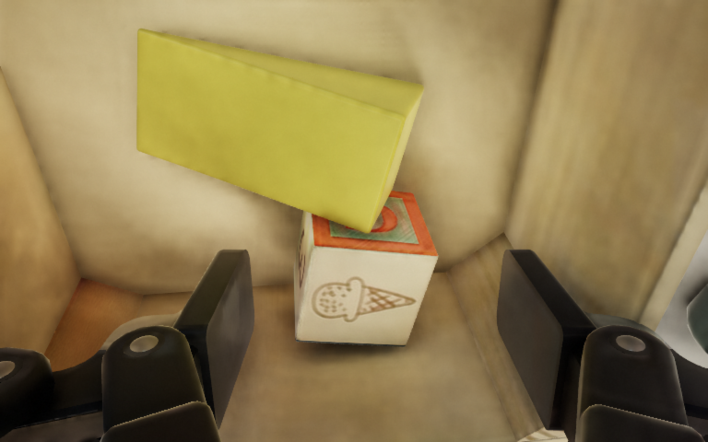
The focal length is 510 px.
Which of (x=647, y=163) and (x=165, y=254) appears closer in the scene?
(x=647, y=163)

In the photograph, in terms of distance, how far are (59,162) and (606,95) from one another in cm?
12.3

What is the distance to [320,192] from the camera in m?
0.114

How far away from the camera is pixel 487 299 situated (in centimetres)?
14.1

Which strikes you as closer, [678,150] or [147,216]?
[678,150]

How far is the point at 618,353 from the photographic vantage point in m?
0.075

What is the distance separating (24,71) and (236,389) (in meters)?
0.086

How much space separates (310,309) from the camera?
0.397 ft

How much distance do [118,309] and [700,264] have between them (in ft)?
0.620

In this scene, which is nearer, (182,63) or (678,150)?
(678,150)

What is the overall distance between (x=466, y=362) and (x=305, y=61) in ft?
0.276

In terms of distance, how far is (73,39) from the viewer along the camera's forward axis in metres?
0.107

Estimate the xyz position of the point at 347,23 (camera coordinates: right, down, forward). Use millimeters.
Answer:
(-2, -44, 112)

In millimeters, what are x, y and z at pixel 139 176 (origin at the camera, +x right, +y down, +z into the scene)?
(-54, -11, 127)

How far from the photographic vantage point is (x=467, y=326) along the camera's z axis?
0.458ft

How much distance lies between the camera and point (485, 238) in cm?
15.3

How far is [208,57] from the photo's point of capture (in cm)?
10.5

